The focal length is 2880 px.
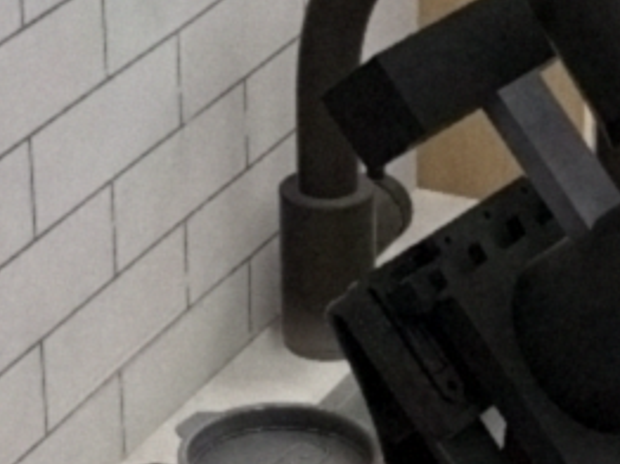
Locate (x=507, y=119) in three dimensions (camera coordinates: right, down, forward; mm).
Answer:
(54, -31, 795)

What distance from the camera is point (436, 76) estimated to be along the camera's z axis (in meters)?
0.780

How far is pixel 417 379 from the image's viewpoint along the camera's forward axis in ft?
2.610

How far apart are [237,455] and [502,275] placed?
149 mm

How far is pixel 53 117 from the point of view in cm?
94.4

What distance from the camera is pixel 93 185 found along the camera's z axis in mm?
978

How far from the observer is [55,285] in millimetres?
967

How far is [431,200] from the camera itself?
48.39 inches

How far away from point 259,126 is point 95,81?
13.2 centimetres

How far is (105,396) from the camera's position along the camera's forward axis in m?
1.015

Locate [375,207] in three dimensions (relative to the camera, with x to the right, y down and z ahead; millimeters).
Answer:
(25, -9, 1088)

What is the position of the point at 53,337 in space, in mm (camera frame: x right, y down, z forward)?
(-87, 36, 973)

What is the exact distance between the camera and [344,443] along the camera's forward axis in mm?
929

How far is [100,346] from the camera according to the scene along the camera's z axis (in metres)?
1.005
